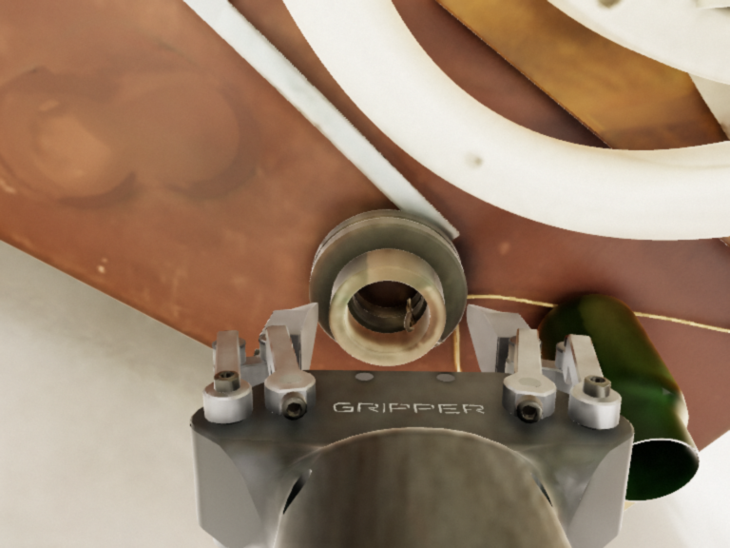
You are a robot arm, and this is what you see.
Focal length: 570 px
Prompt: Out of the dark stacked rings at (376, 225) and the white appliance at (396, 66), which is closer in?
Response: white appliance

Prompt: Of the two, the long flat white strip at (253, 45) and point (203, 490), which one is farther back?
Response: long flat white strip at (253, 45)

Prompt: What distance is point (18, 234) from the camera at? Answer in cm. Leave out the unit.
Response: 25.6

